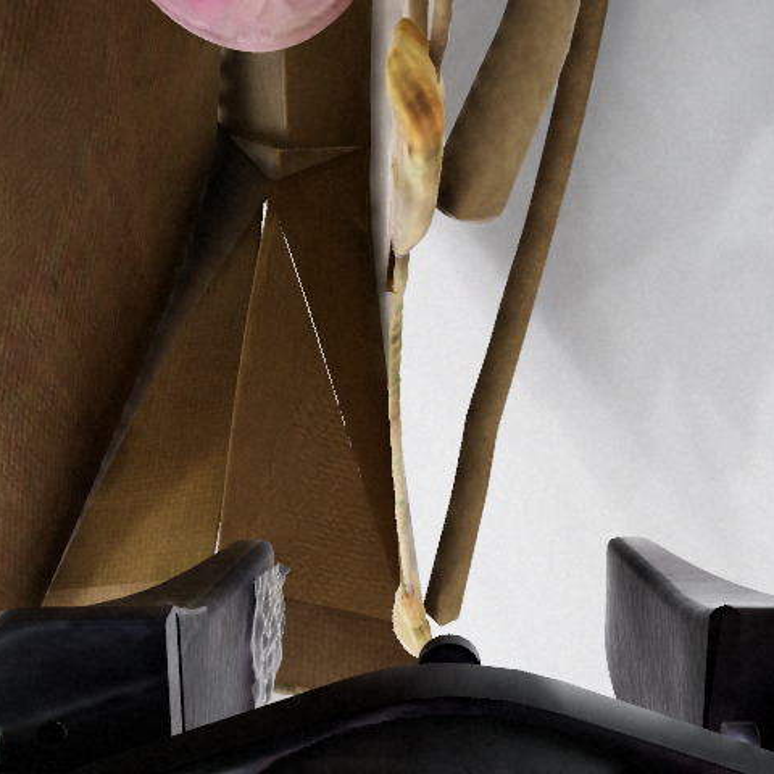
Q: Depth reading at the surface at <376, 432>?
a. 406 mm b. 581 mm
A: a
Q: Left or right of the claw is the surface at <228, 8>?
a. left b. right
A: a
Q: how far forward must the claw go to be level with the surface at <228, 8>
a. 116 mm b. 207 mm
A: a
Q: Should you shift left or right to be lined up with the surface at <376, 432>?
a. right b. left
A: b
Q: In the robot's wrist image, does the tool tip move up or down to aim at the surface at <228, 8>?
a. up b. down
A: a
